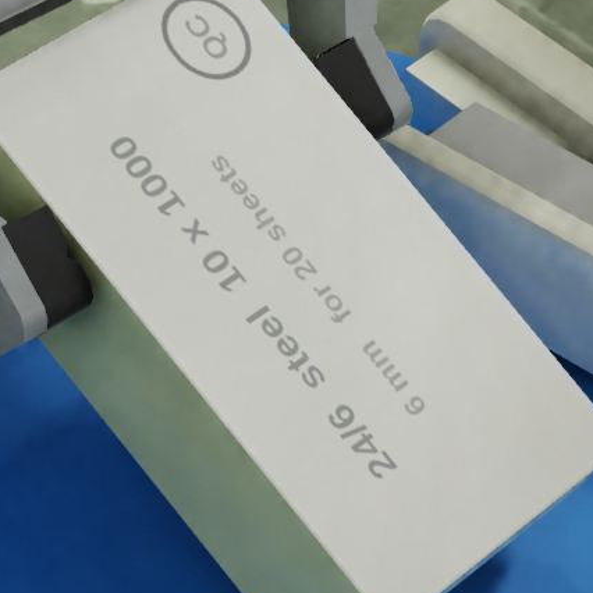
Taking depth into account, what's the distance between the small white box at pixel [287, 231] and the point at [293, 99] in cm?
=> 2.6
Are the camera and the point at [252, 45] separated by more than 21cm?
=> Yes
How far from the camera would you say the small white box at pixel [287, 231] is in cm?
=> 45.8
